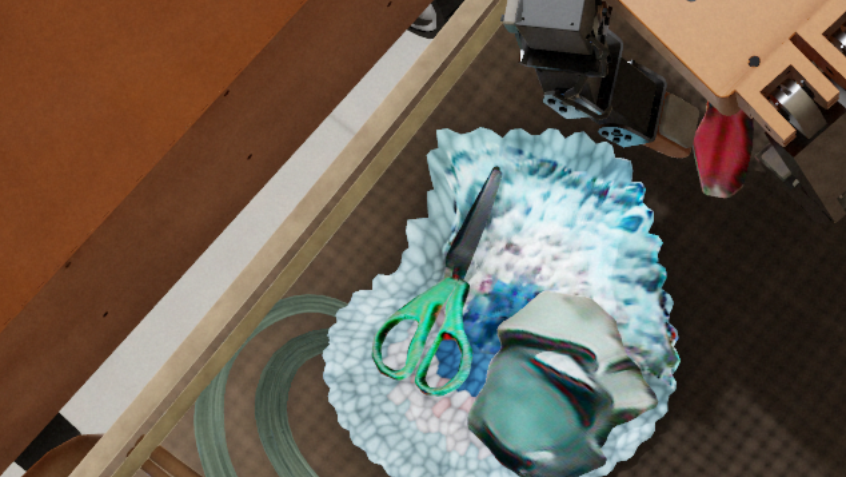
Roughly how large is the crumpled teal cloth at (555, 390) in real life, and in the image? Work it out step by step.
Physical span ~ 10.0 cm
Edges: (496, 458), (616, 322)
Span in pixels = sqrt((616 - 496)**2 + (458 - 322)**2) = 181 px
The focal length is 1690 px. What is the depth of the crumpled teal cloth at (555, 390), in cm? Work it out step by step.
Depth = focal length * physical span / span in pixels = 1690 * 10.0 / 181 = 93.4 cm
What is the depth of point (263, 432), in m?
0.94
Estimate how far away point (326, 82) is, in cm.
107.1
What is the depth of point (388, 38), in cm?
110.8
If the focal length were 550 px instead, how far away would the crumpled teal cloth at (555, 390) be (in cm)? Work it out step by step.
Depth = focal length * physical span / span in pixels = 550 * 10.0 / 181 = 30.4 cm
